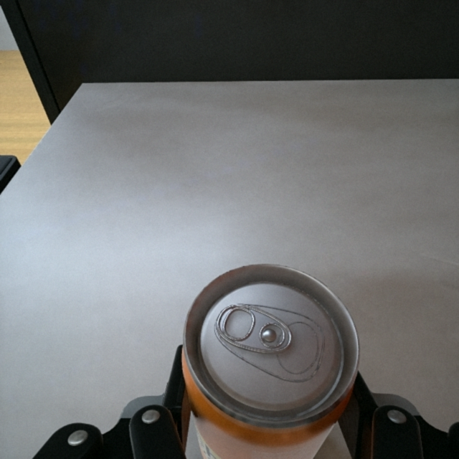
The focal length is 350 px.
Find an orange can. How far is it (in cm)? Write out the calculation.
Location: (245, 399)
Edge pixels: (182, 361), (359, 361)
Size in the image = 359 - 182 = 177 px
Actual size ≈ 5.0 cm
Distance from the camera = focal length × actual size / size in the image = 350 × 5.0 / 177 = 9.9 cm
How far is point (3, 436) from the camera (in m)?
0.18
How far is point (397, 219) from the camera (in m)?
0.28
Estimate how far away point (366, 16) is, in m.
0.42
